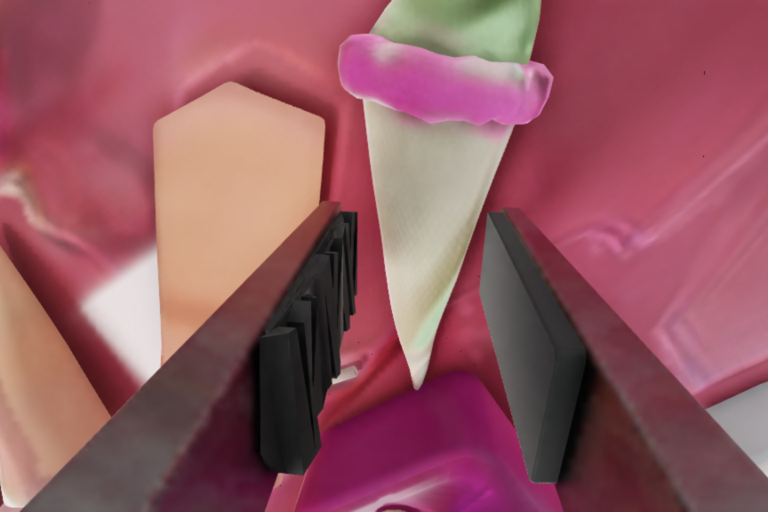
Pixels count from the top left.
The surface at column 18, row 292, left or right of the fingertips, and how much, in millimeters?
left by 104
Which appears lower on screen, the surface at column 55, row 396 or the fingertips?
the surface at column 55, row 396
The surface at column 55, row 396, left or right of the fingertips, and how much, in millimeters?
left by 96
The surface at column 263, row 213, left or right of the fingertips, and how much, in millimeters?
left by 39
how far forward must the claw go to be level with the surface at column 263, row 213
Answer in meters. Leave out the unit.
0.02
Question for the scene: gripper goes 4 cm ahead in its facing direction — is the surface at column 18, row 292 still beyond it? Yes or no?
no
